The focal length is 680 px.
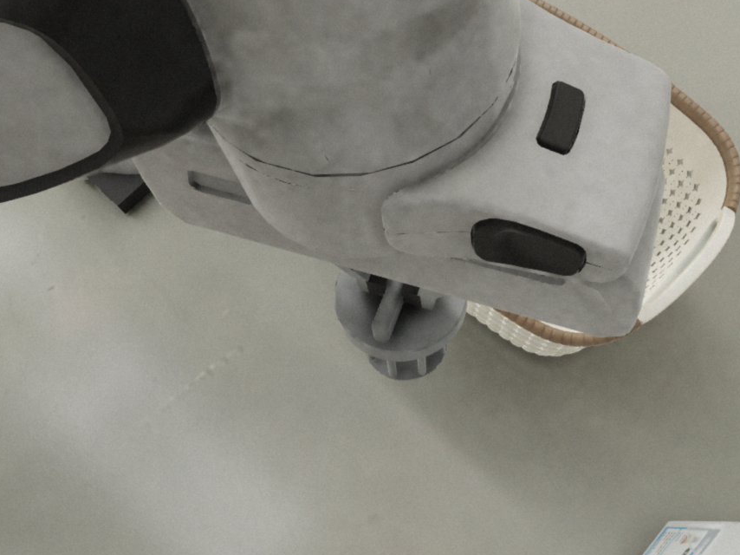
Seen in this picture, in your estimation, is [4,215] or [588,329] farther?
[4,215]

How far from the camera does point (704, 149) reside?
0.535 metres

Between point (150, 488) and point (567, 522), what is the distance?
0.368 metres

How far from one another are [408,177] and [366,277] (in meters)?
0.150

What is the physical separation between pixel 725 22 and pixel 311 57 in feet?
2.470

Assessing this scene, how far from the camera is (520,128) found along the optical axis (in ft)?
0.581

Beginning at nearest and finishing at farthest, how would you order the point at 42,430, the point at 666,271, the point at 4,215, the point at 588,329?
the point at 588,329 < the point at 666,271 < the point at 42,430 < the point at 4,215

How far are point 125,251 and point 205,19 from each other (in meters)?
0.603

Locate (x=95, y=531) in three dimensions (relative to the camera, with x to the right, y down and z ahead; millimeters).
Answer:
(-240, 223, 599)

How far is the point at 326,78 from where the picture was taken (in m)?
0.137

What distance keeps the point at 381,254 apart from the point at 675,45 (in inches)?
25.88

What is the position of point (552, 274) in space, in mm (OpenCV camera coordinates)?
(55, -1, 204)

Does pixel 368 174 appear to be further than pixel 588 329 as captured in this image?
No

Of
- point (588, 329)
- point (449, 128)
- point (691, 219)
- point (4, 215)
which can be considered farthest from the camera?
point (4, 215)

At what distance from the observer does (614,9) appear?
739mm

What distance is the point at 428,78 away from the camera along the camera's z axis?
14.5 centimetres

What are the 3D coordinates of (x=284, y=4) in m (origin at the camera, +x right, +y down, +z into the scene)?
(-0.014, -0.045, 0.115)

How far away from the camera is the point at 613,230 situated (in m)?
0.173

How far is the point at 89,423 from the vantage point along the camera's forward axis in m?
0.630

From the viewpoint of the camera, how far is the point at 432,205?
0.559 ft

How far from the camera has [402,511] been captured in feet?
1.927

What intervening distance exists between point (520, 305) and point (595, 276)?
71mm

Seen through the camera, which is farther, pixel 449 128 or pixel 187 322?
pixel 187 322
